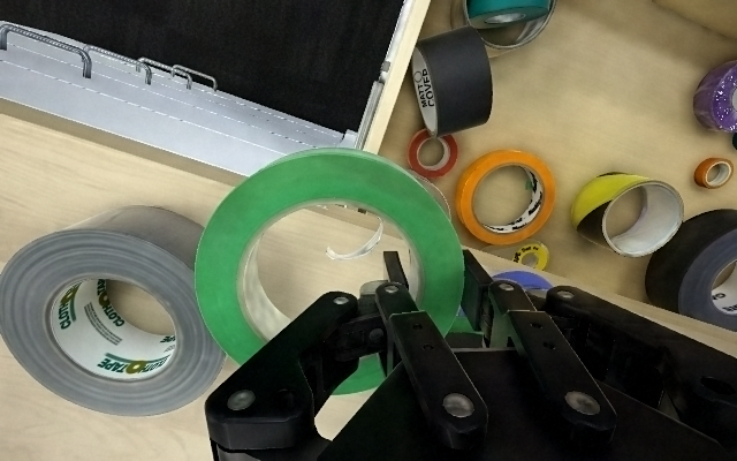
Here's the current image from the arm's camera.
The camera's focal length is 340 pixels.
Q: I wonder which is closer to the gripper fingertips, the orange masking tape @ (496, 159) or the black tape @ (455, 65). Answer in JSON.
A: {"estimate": "black tape"}
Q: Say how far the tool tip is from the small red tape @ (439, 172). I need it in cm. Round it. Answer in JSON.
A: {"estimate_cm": 22}
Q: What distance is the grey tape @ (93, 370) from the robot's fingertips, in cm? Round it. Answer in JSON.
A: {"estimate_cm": 23}
